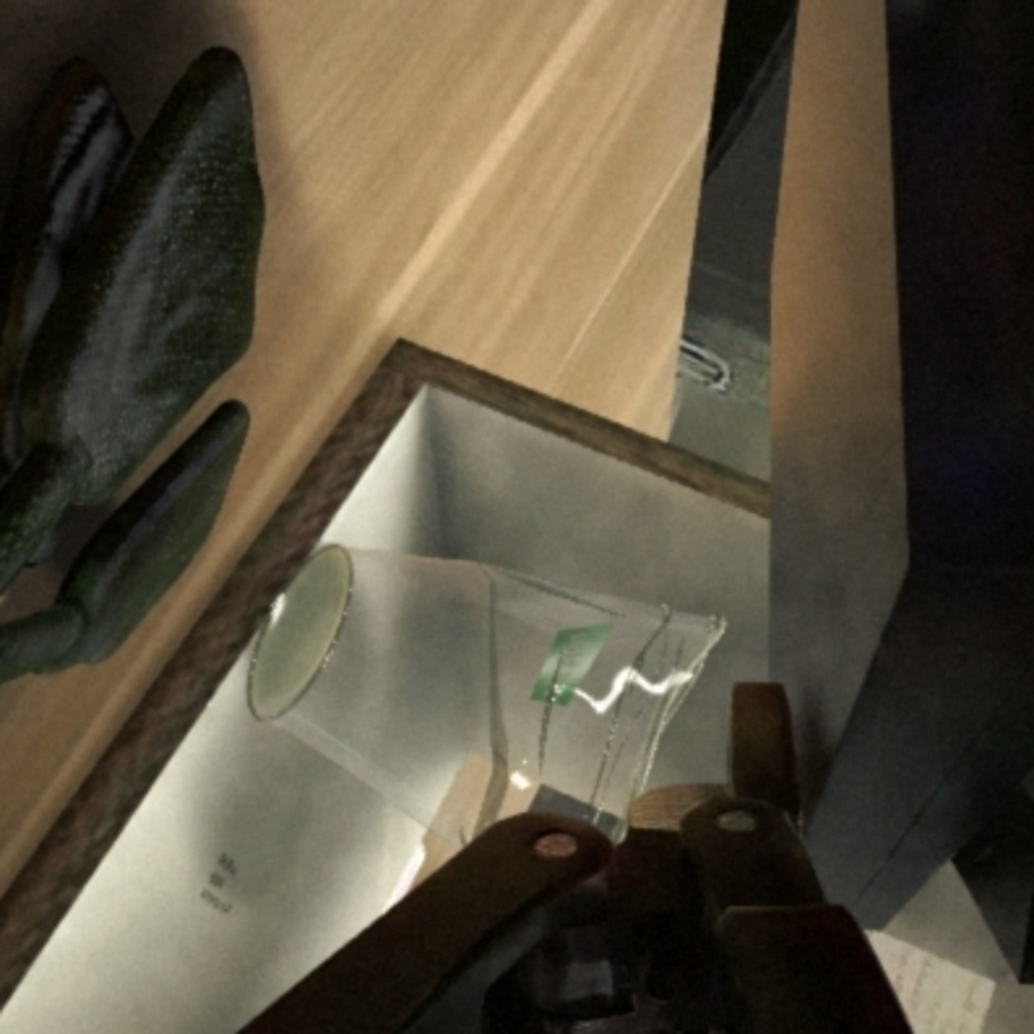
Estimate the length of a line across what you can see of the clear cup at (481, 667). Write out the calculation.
Real size ≈ 8.2 cm
Endpoints: (443, 840), (504, 568)
Apparent size = √((504 − 443)² + (840 − 568)²) = 279 px
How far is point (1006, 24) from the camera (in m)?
0.102
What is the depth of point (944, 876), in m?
0.522
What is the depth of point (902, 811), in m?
0.144
